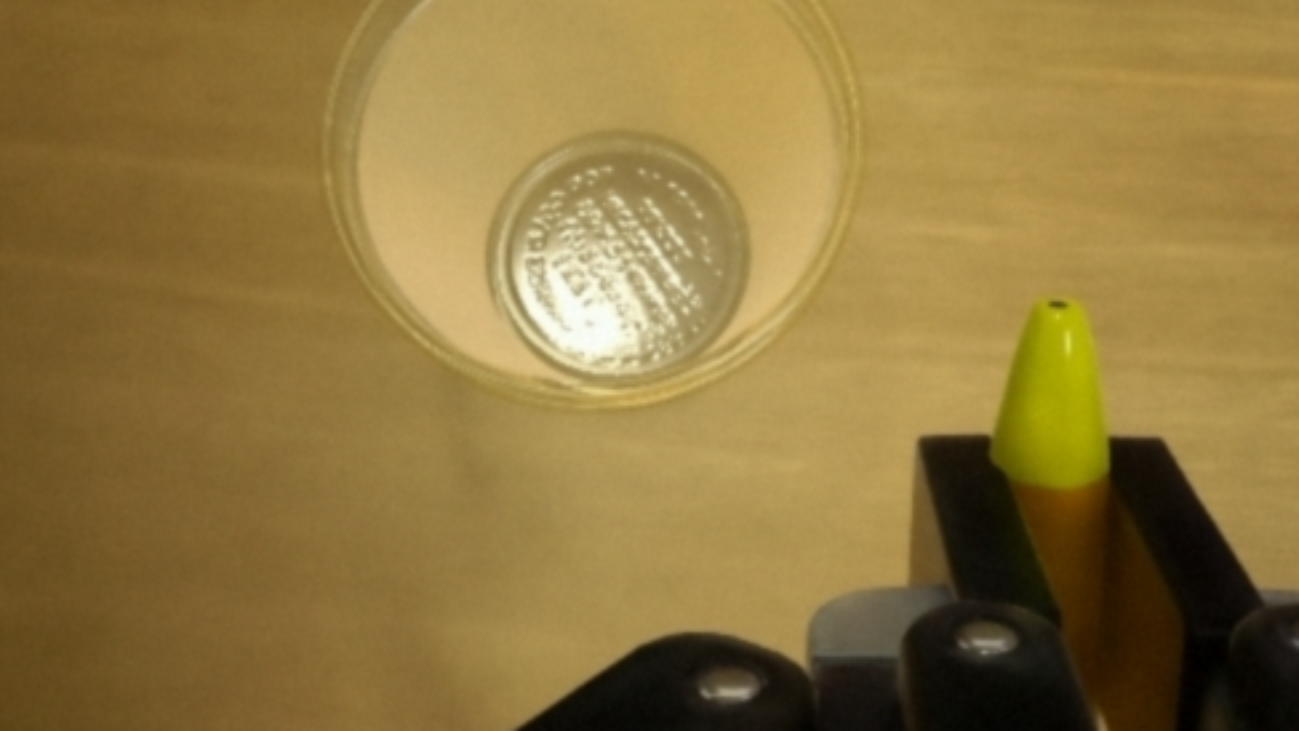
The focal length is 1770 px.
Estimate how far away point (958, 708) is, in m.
0.113
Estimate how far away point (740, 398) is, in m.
0.371
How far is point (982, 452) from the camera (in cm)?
16.1
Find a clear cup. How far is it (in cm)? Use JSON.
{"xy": [548, 132], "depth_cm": 37.2}
